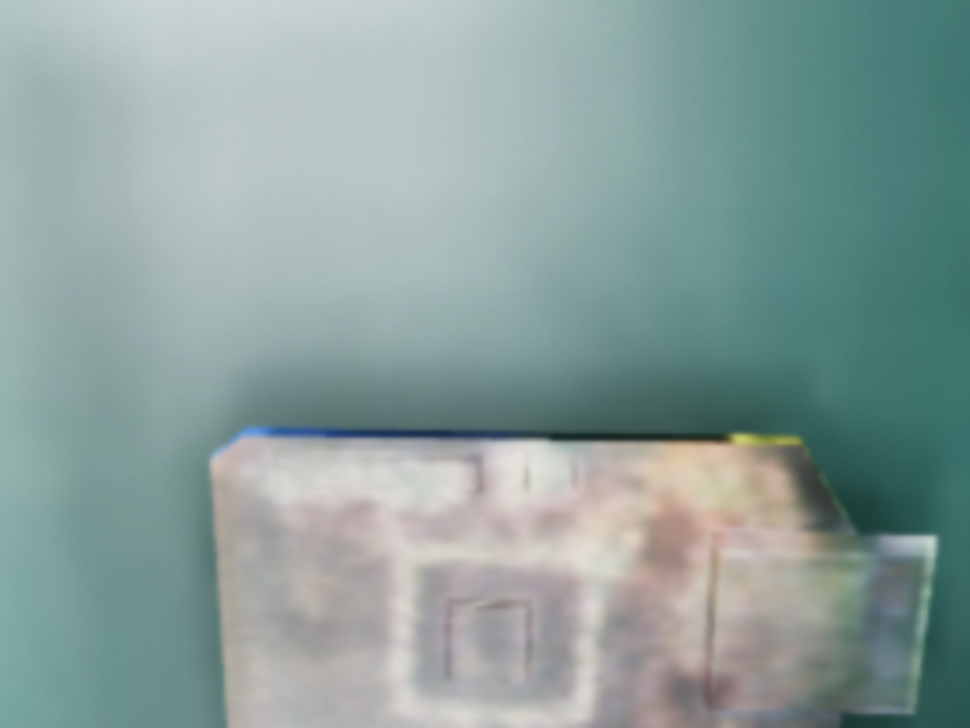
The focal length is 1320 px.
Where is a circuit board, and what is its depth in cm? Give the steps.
Location: (597, 680)
Opposite edges: (220, 619), (923, 630)
Size in the image = sqrt((923 - 220)**2 + (630 - 619)**2) = 703 px
True size ~ 6.1 cm
Distance = focal length * true size / size in the image = 1320 * 6.1 / 703 = 11.5 cm
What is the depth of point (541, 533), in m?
0.114
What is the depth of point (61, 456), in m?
0.117
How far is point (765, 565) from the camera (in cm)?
11.2
